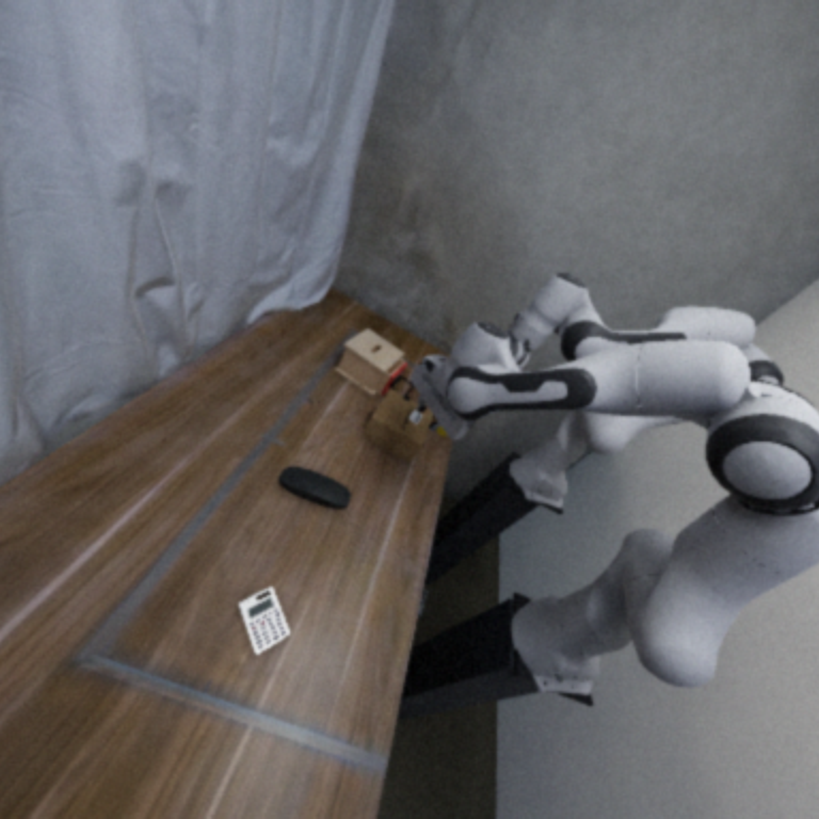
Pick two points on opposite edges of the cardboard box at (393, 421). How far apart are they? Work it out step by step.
Physical size: about 15.3 cm
Opposite edges: (375, 411), (424, 439)
Apparent size = sqrt((424 - 375)^2 + (439 - 411)^2) = 56 px
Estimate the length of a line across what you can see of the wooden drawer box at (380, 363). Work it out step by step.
Physical size: about 17.6 cm
Opposite edges: (363, 390), (392, 345)
Apparent size = sqrt((392 - 363)^2 + (390 - 345)^2) = 54 px
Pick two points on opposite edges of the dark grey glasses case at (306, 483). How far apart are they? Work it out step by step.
Physical size: about 16.2 cm
Opposite edges: (280, 473), (349, 501)
Apparent size = sqrt((349 - 280)^2 + (501 - 473)^2) = 74 px
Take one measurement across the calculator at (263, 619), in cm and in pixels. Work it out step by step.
Physical size: about 8.4 cm
Opposite edges: (254, 595), (273, 643)
Apparent size = sqrt((273 - 254)^2 + (643 - 595)^2) = 52 px
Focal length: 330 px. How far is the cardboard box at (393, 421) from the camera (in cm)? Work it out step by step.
Depth = focal length * physical size / apparent size = 330 * 15.3 / 56 = 90.2 cm
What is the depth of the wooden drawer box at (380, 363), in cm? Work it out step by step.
Depth = focal length * physical size / apparent size = 330 * 17.6 / 54 = 107.6 cm
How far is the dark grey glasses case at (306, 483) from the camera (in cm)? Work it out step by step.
Depth = focal length * physical size / apparent size = 330 * 16.2 / 74 = 72.2 cm
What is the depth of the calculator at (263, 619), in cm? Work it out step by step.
Depth = focal length * physical size / apparent size = 330 * 8.4 / 52 = 53.3 cm
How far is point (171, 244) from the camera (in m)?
0.609
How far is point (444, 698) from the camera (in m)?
0.965
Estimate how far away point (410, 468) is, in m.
0.944
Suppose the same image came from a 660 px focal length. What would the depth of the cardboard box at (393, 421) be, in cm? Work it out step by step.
Depth = focal length * physical size / apparent size = 660 * 15.3 / 56 = 180.3 cm
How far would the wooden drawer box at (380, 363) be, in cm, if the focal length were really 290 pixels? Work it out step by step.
Depth = focal length * physical size / apparent size = 290 * 17.6 / 54 = 94.5 cm
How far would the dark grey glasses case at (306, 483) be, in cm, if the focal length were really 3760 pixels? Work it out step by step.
Depth = focal length * physical size / apparent size = 3760 * 16.2 / 74 = 823.1 cm
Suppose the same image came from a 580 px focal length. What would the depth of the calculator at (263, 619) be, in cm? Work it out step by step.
Depth = focal length * physical size / apparent size = 580 * 8.4 / 52 = 93.7 cm
